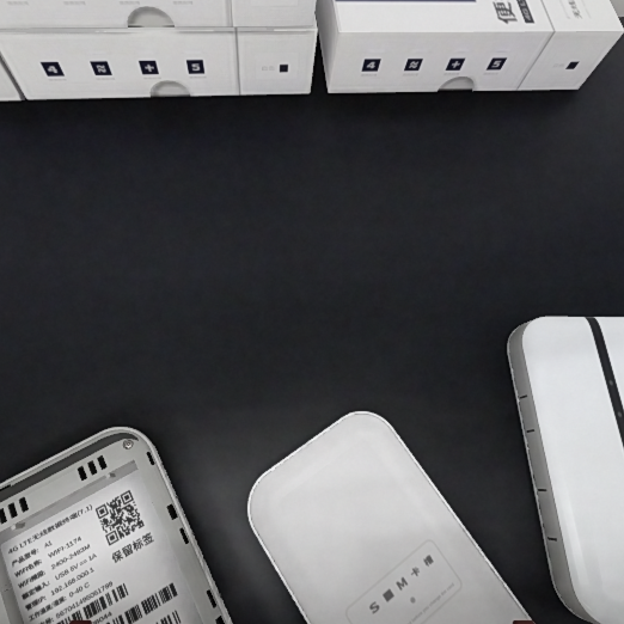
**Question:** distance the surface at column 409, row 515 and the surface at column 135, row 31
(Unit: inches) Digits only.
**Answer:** 8.8

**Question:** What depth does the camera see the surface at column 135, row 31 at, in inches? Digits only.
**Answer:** 7.5

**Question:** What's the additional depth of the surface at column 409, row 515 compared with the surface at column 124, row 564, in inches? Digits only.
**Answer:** 0.9

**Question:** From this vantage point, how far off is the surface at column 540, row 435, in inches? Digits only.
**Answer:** 6.9

